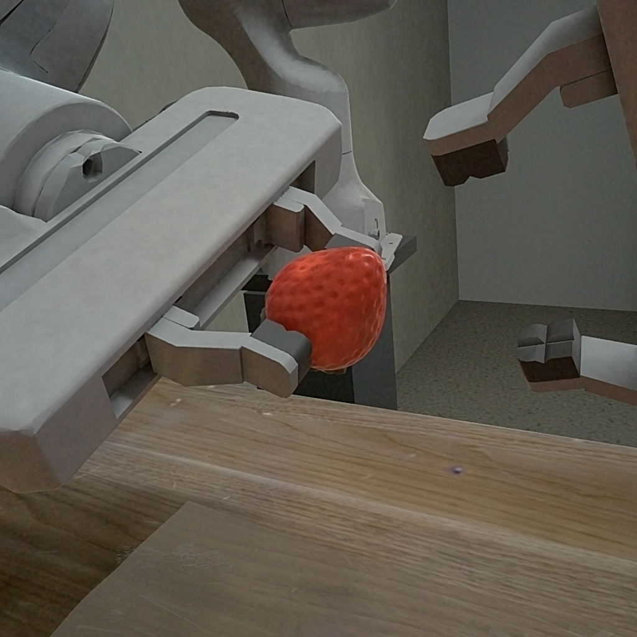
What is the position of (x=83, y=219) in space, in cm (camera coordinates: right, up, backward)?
(-8.6, 3.6, -23.4)

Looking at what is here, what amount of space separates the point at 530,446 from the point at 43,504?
0.320 meters

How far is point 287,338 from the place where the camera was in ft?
0.676

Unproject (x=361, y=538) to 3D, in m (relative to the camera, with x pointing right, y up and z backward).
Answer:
(0.024, -0.122, -0.356)

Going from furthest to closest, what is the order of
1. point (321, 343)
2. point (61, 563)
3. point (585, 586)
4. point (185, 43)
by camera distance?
point (185, 43)
point (61, 563)
point (585, 586)
point (321, 343)

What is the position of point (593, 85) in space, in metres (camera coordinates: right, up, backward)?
(0.060, 0.051, -0.141)

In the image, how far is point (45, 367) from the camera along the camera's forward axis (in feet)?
0.600

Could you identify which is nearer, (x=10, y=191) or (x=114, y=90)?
(x=10, y=191)

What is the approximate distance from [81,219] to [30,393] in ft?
0.266

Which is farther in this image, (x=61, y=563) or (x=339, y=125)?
(x=61, y=563)

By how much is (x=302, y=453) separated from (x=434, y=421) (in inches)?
3.92

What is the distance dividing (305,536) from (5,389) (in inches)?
8.87

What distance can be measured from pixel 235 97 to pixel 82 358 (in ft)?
0.516

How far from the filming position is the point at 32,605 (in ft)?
1.089

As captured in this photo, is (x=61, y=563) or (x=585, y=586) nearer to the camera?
(x=585, y=586)

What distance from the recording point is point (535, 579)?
316 mm

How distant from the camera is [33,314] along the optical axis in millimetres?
198

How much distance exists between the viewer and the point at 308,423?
1.572 ft

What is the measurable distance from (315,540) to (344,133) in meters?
0.502

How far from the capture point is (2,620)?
1.064 feet

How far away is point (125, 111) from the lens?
1.182 meters

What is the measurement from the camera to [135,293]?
0.671 ft

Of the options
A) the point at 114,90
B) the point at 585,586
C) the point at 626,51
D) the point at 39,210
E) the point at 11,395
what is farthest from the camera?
the point at 114,90
